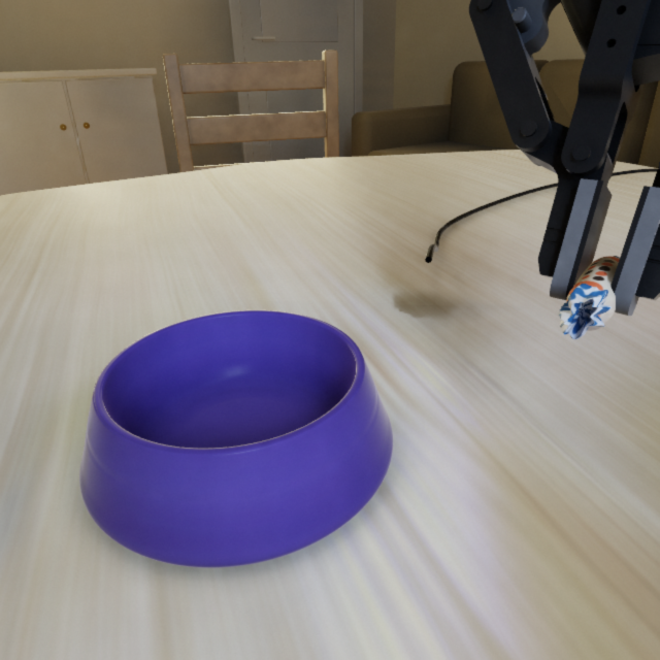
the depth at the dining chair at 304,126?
1.246 meters
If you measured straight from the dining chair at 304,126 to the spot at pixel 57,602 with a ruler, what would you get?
1.238 meters
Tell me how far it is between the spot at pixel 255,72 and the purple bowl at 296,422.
1.150 meters
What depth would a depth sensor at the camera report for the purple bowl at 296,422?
0.214 meters
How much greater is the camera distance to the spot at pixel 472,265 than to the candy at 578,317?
0.233 meters
